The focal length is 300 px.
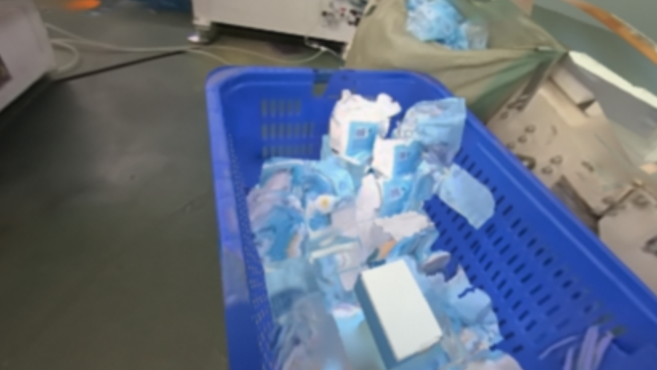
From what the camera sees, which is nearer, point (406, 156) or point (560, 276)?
point (560, 276)

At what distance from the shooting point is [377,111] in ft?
2.21

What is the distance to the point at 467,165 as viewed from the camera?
2.018 ft

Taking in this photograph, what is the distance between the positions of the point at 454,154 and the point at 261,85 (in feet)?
1.39

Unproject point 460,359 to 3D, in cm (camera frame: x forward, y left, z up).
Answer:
(52.8, -23.0, -30.1)

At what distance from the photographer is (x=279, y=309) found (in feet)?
1.67

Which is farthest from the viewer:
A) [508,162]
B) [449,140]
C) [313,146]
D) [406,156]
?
[313,146]

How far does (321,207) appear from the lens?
1.860 feet

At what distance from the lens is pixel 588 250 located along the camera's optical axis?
41.8 centimetres

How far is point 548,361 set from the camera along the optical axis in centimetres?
48.9

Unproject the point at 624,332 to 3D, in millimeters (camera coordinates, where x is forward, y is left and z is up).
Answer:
(389, -406, -202)

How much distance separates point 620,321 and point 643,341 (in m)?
0.03

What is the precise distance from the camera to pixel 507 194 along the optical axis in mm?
534

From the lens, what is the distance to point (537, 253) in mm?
491

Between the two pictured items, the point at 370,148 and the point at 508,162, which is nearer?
the point at 508,162

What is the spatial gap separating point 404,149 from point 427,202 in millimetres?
160

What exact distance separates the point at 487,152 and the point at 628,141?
229 millimetres
